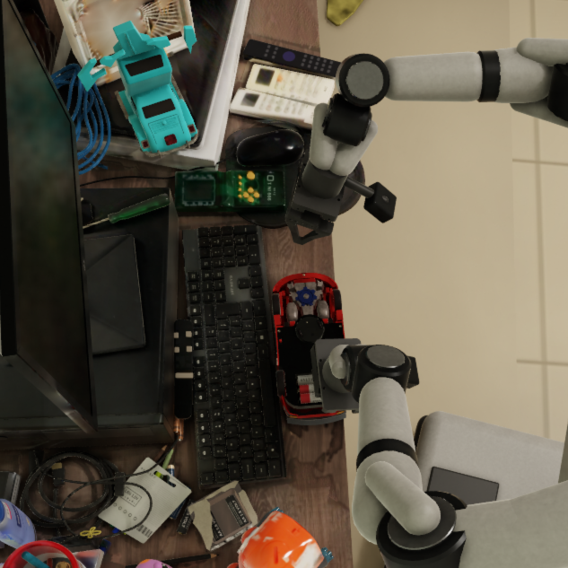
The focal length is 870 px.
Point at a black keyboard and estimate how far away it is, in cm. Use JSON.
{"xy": [227, 393], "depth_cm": 130.4}
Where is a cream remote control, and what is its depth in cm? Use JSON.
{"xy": [313, 84], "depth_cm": 153.0}
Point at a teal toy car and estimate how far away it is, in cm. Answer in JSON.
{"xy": [157, 135], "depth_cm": 135.7}
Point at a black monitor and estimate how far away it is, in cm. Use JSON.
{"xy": [40, 336], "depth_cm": 91.7}
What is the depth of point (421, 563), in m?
0.736
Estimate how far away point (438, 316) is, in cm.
222.1
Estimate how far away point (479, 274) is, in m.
2.277
